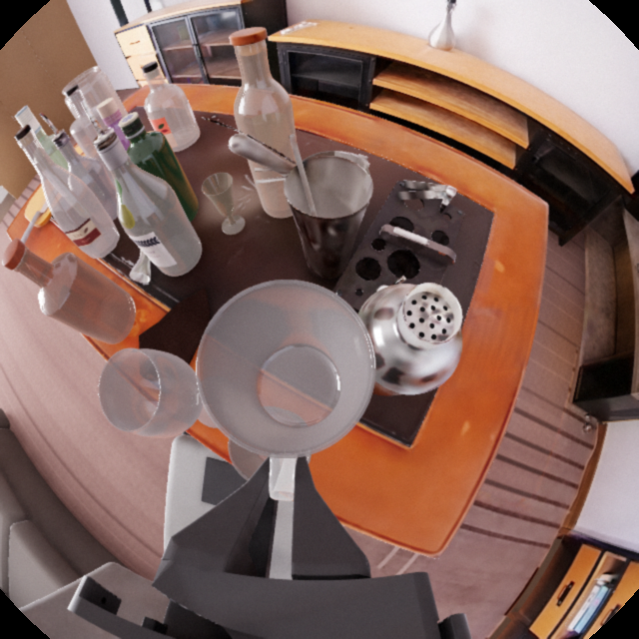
In this image, the depth of the clear glass bottle located at (105, 307) is roughly 32.2 centimeters.
The straight-line distance between the clear glass bottle located at (105, 307) and the clear stemmed wine glass located at (154, 386) is 16.6 centimeters.
The actual distance between the spot at (441, 440) and the spot at (365, 264) is close to 28.4 centimeters.
The estimated distance from the spot at (485, 363) to the spot at (379, 222) is 26.0 centimeters.
From the viewpoint of this photo, the clear stemmed wine glass located at (154, 386) is 25.8 centimeters away.
The segment joining the spot at (532, 282) and the spot at (576, 348) has a length of 106.9 centimeters.
